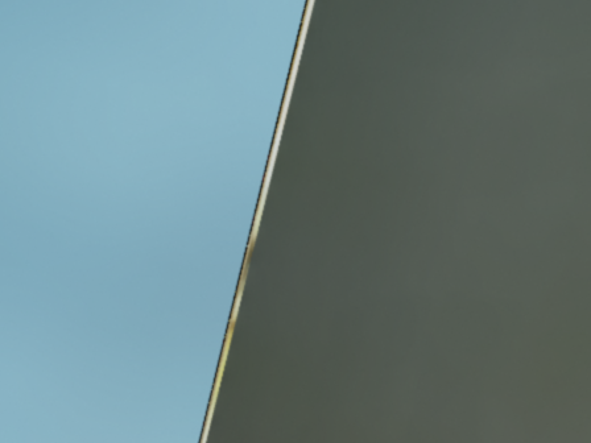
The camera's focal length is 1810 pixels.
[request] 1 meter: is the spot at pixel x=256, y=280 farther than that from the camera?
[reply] Yes
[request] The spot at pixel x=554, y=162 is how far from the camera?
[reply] Roughly 1.5 meters from the viewpoint.
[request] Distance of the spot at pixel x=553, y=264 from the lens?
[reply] Close to 1.6 meters.
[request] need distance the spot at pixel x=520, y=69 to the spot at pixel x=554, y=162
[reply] Estimated: 0.1 meters.
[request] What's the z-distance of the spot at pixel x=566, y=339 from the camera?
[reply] 1.6 meters or so.
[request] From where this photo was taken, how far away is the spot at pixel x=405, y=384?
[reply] Estimated at 1.7 meters.
